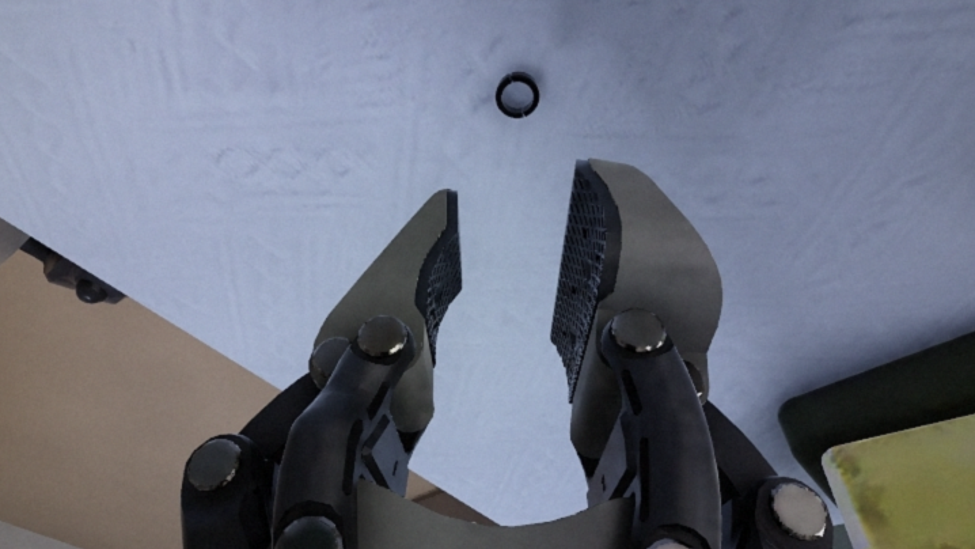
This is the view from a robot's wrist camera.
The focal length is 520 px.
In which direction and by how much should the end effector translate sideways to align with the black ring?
0.4cm left

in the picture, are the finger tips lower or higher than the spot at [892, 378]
higher

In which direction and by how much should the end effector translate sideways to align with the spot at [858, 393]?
15.0cm right

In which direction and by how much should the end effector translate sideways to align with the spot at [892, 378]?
16.0cm right

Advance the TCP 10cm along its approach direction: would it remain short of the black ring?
no

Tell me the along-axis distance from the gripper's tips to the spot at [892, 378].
roughly 1.4cm

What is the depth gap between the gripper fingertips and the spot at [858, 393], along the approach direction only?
roughly 1.0cm

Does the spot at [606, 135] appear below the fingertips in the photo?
no

